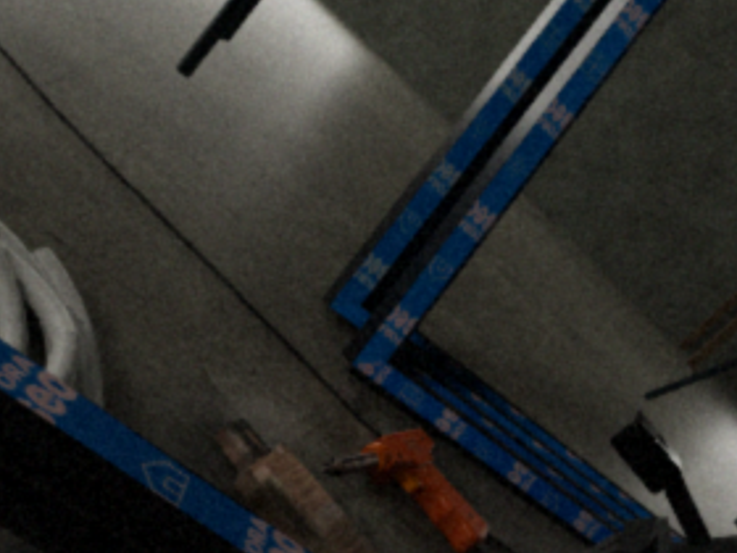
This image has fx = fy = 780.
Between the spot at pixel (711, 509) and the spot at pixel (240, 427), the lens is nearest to the spot at pixel (240, 427).
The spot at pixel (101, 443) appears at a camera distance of 36.8 centimeters.
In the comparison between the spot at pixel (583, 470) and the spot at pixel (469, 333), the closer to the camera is the spot at pixel (583, 470).
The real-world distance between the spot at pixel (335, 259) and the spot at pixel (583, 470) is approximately 45.8 centimeters.
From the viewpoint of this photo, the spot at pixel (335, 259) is 112.1 centimeters away.
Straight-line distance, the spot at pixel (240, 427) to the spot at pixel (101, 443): 21.0 centimeters.
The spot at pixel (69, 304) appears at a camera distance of 54.3 centimeters.
